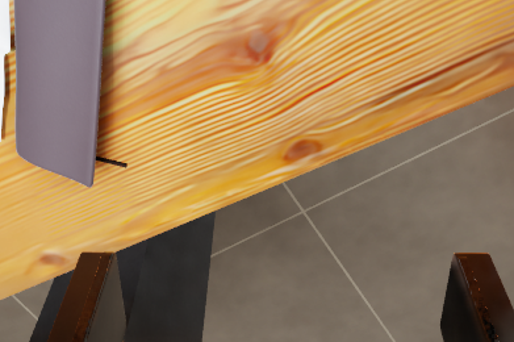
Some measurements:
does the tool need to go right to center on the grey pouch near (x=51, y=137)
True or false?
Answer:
false
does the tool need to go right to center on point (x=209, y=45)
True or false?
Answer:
false
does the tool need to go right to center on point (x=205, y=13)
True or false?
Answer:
false
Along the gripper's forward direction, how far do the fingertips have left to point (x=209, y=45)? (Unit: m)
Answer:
0.184 meters
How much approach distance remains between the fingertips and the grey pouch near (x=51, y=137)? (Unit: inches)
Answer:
6.6 inches
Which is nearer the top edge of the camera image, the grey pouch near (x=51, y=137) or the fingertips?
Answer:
the grey pouch near (x=51, y=137)
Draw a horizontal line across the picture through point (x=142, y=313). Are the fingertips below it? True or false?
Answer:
false
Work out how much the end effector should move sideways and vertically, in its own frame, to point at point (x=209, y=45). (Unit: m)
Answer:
0.030 meters left, then 0.024 meters down
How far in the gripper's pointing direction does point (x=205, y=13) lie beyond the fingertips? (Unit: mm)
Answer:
185 millimeters
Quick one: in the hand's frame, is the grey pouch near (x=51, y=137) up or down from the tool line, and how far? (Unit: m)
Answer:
0.064 meters down
